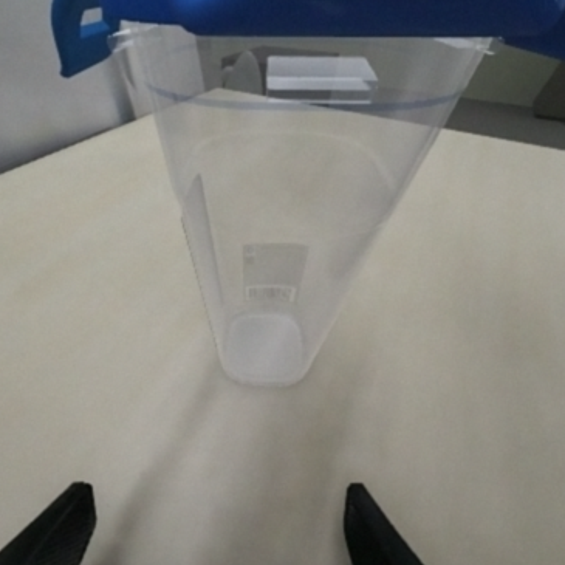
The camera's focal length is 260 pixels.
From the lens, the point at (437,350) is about twenty centimetres away.
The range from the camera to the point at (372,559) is nine centimetres.
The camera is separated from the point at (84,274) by twenty-one centimetres.
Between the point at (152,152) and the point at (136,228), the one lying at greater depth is the point at (152,152).
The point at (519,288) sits twenty-five centimetres from the camera.
